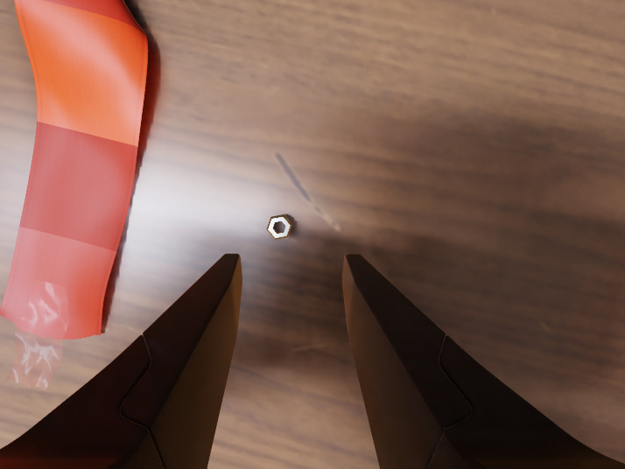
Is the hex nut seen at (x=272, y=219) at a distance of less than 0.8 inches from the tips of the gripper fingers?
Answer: No.
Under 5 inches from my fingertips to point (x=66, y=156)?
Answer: Yes.
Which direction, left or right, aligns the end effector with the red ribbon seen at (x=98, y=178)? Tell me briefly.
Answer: For alignment with the red ribbon seen at (x=98, y=178), the direction of travel is left.
